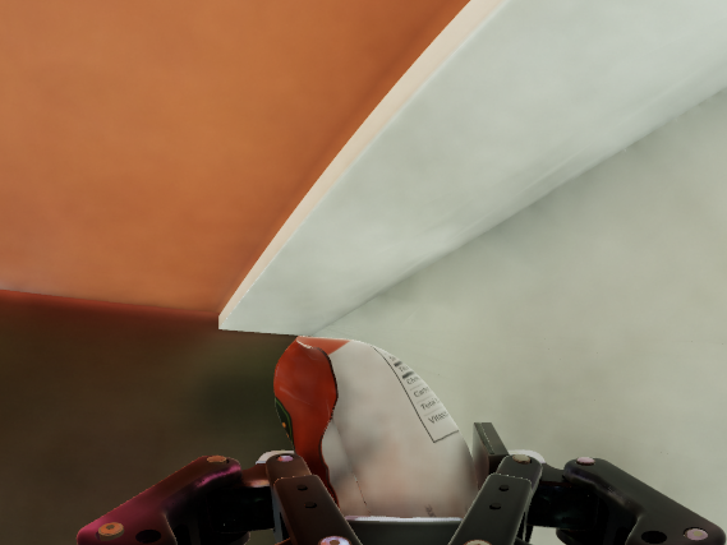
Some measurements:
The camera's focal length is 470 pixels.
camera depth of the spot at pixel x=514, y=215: 25.5 cm.
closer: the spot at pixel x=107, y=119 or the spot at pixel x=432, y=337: The spot at pixel x=107, y=119.
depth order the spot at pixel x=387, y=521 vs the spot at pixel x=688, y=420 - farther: The spot at pixel x=688, y=420.
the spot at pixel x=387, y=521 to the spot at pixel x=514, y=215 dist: 19.7 cm.
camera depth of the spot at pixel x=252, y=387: 47.4 cm.
